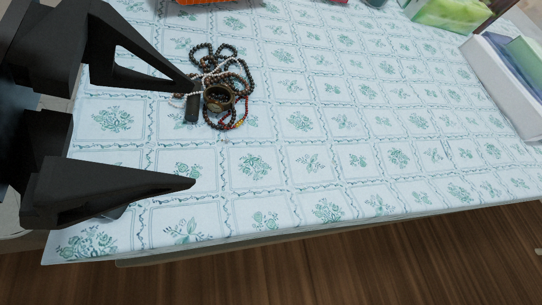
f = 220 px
Who's closer to the camera, the reddish brown bead necklace located at (208, 83) or the spot at (1, 61)? -> The spot at (1, 61).
Give the depth of the dark brown bead necklace located at (210, 47) relative to the camera. (Unit: centimeters) -> 42.3 centimeters.
Estimate the camera's range to the dark brown bead bracelet located at (210, 122). (Unit: centimeters) -> 34.9 centimeters.
I'd like the distance from the camera to the spot at (499, 70). (Unit: centimeters) -> 63.0 centimeters.
From the camera's viewpoint, is the dark lipstick tube located at (193, 111) closer in than the spot at (148, 62)? (yes/no) -> No.
